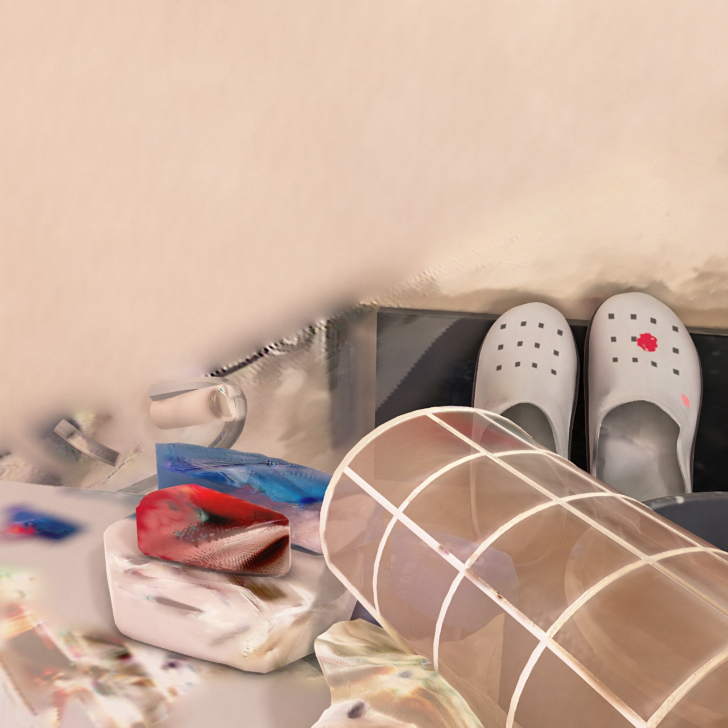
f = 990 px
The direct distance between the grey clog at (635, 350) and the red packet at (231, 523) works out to 41.6 cm.
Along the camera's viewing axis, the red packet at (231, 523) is 83.4 cm out.
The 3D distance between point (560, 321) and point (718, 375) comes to 17.4 cm.
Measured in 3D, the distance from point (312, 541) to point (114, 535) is 18.7 cm.
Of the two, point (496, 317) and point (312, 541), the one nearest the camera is point (312, 541).
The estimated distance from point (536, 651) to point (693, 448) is 45.6 cm.
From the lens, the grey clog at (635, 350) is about 95.2 cm away.
